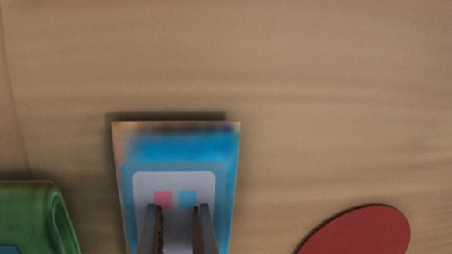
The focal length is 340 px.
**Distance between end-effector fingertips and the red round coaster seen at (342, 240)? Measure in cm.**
10.8 cm in a straight line.

